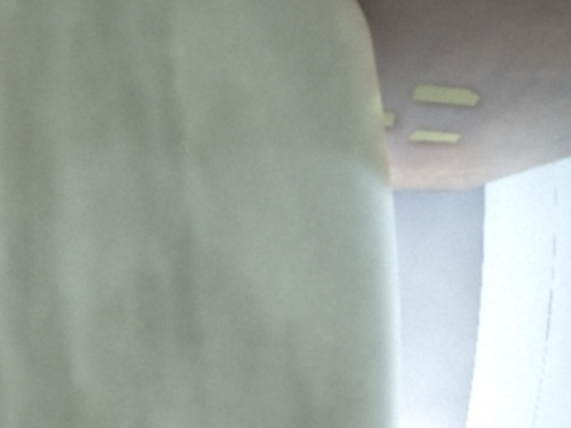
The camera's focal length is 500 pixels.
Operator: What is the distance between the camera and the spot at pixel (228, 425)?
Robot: ~7.7 cm.
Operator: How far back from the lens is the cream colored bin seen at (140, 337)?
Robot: ~7.6 cm.
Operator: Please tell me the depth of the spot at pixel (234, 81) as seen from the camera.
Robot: ~7.9 cm.
